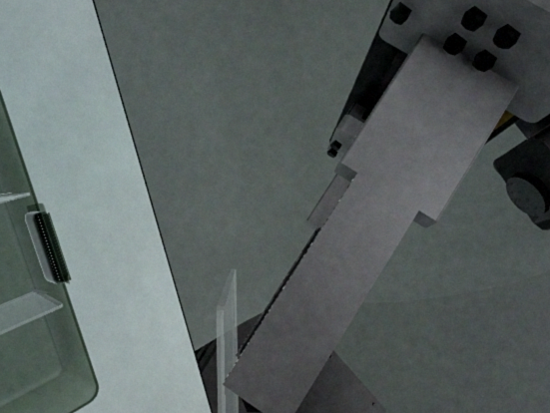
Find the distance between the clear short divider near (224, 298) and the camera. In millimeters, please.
Estimated at 95 mm.
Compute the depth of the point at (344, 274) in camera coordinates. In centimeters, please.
Around 8.6 cm.
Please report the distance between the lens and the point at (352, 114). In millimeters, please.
The point at (352, 114) sits about 159 mm away.
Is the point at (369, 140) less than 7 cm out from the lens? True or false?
false
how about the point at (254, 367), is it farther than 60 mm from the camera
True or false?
true
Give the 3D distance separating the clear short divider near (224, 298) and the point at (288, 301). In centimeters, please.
It comes to 1.6 cm.
